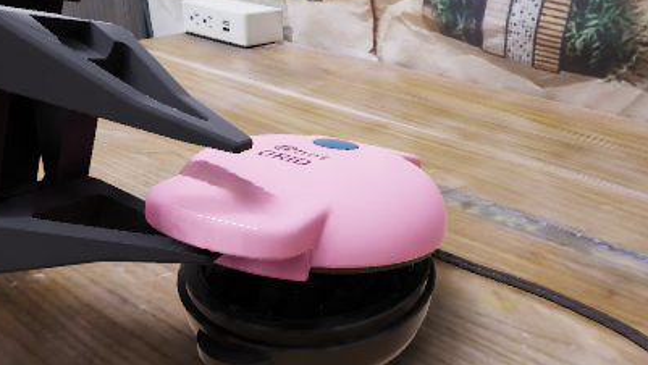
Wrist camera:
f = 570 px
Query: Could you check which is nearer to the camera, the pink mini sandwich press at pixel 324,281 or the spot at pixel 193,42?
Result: pink mini sandwich press at pixel 324,281
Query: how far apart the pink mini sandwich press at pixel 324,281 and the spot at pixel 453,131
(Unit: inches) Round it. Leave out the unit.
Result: 12
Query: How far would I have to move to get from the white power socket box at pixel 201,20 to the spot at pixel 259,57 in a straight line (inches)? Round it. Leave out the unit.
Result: 5
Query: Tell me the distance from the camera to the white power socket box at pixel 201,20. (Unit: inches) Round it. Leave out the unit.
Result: 33
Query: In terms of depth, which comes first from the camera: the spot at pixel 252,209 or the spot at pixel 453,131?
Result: spot at pixel 252,209
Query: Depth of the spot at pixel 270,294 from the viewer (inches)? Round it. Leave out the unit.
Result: 10
